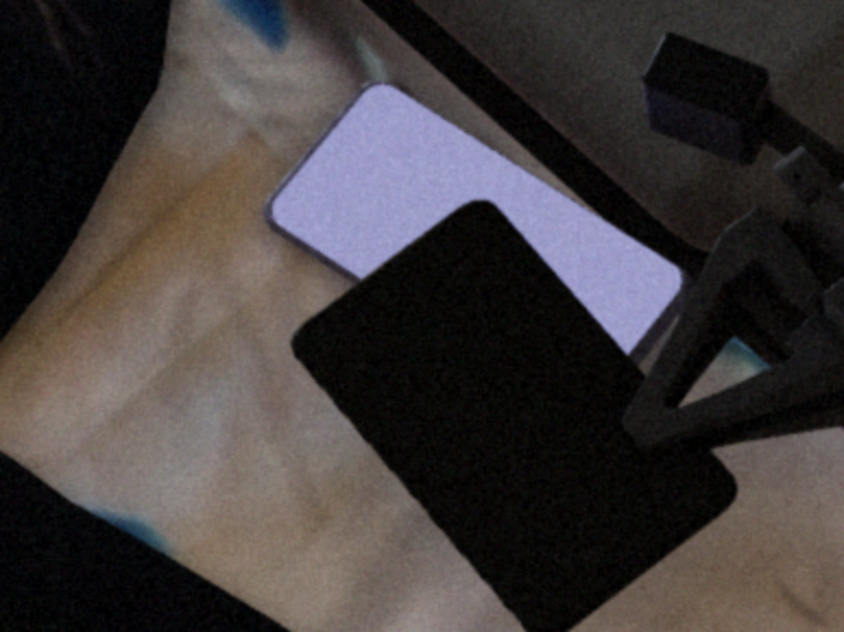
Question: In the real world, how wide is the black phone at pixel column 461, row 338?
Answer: 0.1 m

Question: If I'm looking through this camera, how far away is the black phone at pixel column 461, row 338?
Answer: 1.7 m

